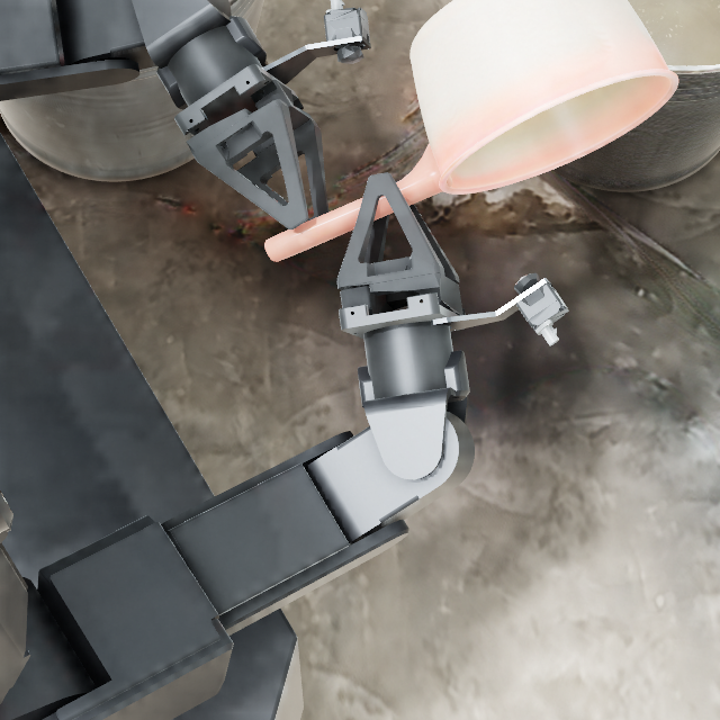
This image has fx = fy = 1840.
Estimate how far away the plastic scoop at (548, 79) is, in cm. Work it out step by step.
Actual span ≈ 15.6 cm
Opposite edges: (419, 105), (662, 58)
Span in pixels = √((662 − 419)² + (105 − 58)²) = 248 px
Depth = focal length × actual span / span in pixels = 1840 × 15.6 / 248 = 115.7 cm
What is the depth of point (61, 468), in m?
1.297
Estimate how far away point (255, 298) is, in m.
1.629
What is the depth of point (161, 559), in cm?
111.6
